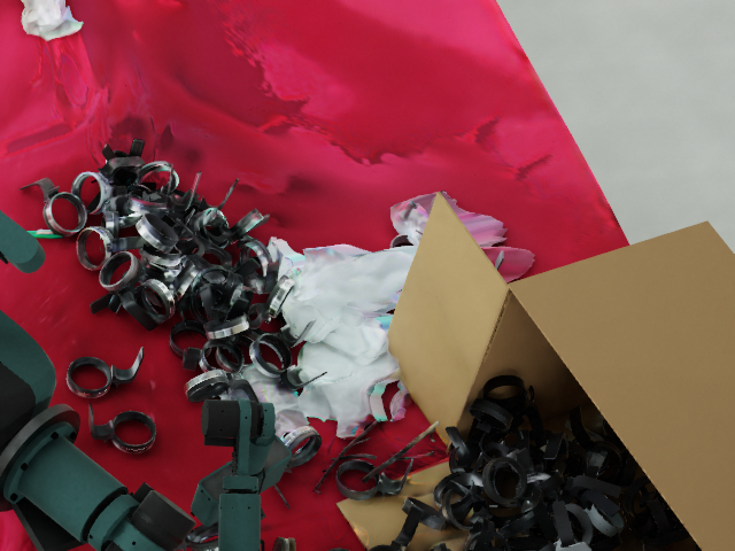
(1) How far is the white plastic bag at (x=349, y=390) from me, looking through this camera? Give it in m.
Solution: 4.3 m
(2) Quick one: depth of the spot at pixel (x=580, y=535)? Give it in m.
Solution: 4.3 m
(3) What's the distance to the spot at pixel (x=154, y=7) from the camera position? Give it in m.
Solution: 4.9 m
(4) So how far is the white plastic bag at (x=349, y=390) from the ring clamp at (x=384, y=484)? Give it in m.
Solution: 0.2 m
